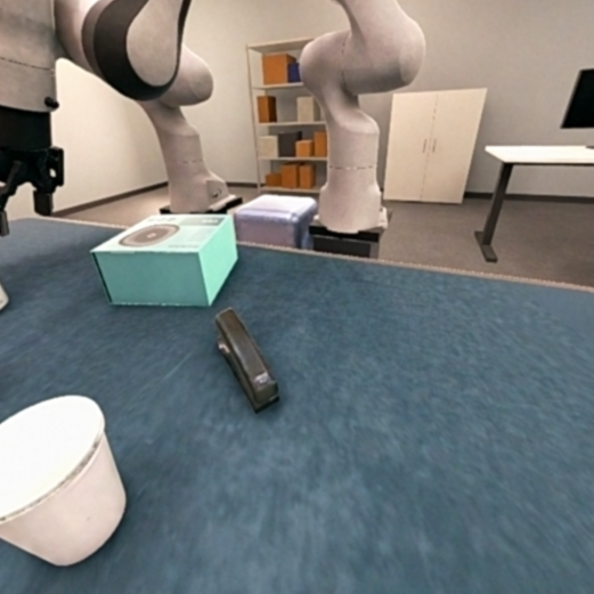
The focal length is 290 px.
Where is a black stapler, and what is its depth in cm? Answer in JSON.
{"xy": [237, 351], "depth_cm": 29.6}
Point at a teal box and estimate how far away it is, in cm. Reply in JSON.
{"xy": [189, 266], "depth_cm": 42.6}
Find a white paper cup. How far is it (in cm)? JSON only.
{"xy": [6, 483], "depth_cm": 18.9}
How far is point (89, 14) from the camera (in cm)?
29.7
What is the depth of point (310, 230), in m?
0.720
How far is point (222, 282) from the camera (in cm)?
51.7
